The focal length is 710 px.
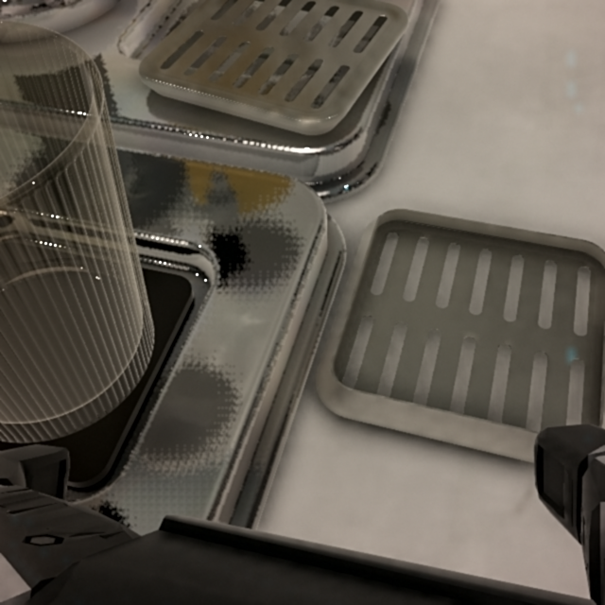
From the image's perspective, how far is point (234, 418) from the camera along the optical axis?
0.219 m

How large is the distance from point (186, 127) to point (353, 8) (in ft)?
0.353

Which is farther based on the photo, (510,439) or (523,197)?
(523,197)

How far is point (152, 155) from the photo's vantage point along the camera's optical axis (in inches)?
11.80

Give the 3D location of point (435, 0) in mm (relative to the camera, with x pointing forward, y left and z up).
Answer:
(405, -76, 172)

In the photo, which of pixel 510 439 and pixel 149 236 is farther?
pixel 149 236

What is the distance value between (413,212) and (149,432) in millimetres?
139

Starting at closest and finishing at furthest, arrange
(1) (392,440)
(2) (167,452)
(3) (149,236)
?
(2) (167,452), (1) (392,440), (3) (149,236)

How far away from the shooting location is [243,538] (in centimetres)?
6.8

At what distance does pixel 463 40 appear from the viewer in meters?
0.387

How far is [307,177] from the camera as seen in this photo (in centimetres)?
30.8

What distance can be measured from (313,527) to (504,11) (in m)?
0.318

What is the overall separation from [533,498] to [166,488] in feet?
0.373

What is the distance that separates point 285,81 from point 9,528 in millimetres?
263

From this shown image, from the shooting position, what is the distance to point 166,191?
0.935ft

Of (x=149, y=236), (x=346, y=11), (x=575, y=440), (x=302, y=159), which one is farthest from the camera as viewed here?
(x=346, y=11)

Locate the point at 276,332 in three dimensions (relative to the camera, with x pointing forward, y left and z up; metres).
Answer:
(0.239, 0.009, -0.010)

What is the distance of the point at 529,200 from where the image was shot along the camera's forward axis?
307mm

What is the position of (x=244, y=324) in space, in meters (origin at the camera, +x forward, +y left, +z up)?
(0.241, 0.020, -0.008)

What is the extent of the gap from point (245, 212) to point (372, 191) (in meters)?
0.068

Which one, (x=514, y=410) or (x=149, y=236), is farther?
(x=149, y=236)

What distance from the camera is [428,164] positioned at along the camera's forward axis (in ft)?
1.063

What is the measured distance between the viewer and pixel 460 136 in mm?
336
